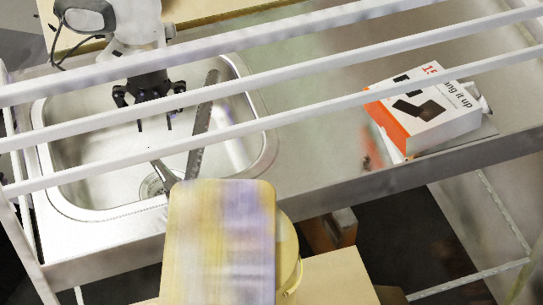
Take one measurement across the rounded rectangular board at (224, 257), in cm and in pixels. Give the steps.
True size ≈ 14.9 cm
Endpoints: (163, 257), (275, 258)
Apparent size = √((275 - 163)² + (258 - 257)²) = 112 px
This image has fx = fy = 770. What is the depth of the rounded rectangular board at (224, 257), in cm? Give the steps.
Distance = focal length × true size / apparent size = 770 × 14.9 / 112 = 102.4 cm
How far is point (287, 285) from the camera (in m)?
1.02
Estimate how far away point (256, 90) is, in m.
1.59
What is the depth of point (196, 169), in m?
1.40
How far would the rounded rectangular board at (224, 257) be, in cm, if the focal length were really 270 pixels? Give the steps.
Distance = focal length × true size / apparent size = 270 × 14.9 / 112 = 35.9 cm
